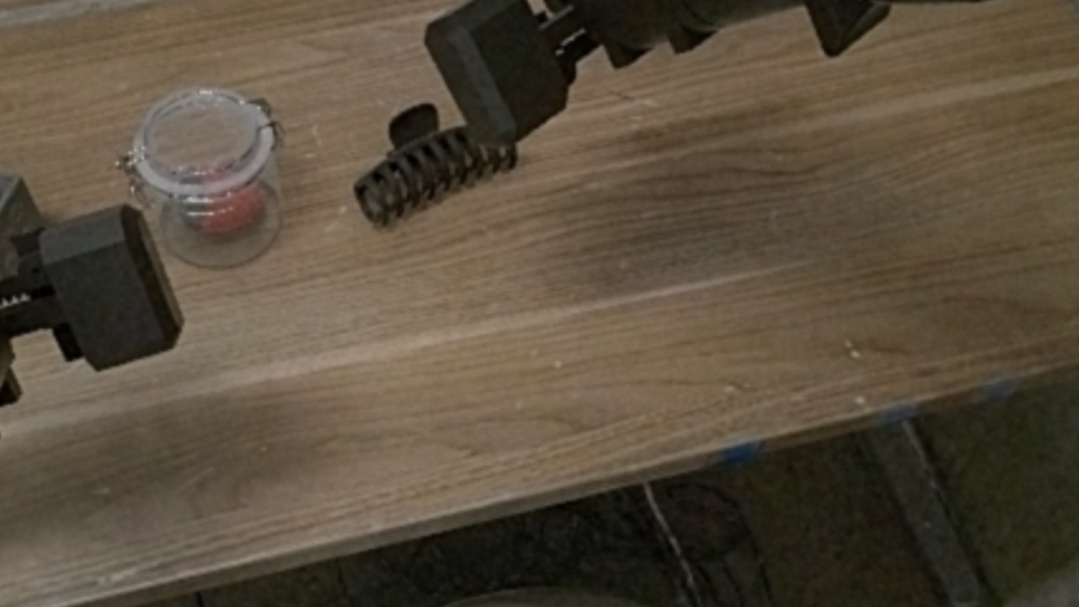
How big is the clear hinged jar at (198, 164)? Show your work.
True size ≈ 10.9 cm
Opposite edges: (196, 264), (201, 86)
Size in the image = √((201 − 196)² + (264 − 86)²) = 178 px
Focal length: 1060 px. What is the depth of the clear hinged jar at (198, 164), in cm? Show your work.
Distance from the camera = focal length × true size ÷ size in the image = 1060 × 10.9 ÷ 178 = 64.9 cm
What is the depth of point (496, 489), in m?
0.594
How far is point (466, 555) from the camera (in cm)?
147.2
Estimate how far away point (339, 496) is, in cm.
59.0
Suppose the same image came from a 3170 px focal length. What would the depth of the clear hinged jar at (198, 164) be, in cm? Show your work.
Distance from the camera = focal length × true size ÷ size in the image = 3170 × 10.9 ÷ 178 = 194.1 cm
